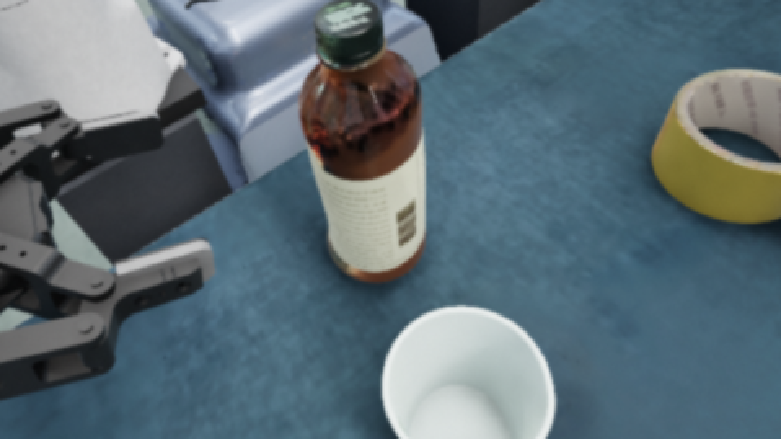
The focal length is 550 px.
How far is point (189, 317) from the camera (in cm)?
37.6
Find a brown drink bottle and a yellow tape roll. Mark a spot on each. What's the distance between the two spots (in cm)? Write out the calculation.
Brown drink bottle: at (354, 106), depth ≈ 25.4 cm
Yellow tape roll: at (706, 190), depth ≈ 35.1 cm
Difference in the image plane ≈ 23.3 cm
Depth difference = 35.1 − 25.4 = 9.7 cm
Total distance = √(difference in the image plane² + depth difference²) = √(23.3² + 9.7²) = 25.2 cm
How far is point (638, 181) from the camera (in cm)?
39.0
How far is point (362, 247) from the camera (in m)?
0.33
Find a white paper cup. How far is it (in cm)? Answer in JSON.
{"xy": [503, 408], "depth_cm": 29.7}
